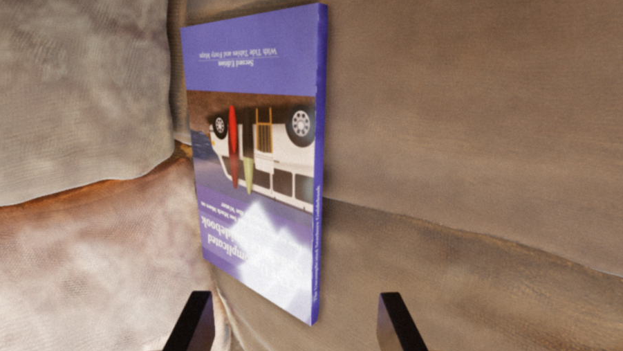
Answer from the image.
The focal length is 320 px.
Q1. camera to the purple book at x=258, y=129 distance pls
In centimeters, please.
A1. 24cm

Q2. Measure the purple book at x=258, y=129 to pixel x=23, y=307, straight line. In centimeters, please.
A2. 24cm

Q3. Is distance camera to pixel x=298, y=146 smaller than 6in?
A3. no

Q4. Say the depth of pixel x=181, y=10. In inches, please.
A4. 11in

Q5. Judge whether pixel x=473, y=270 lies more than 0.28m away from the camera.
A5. no

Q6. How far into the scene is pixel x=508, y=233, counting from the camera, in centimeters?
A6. 18cm

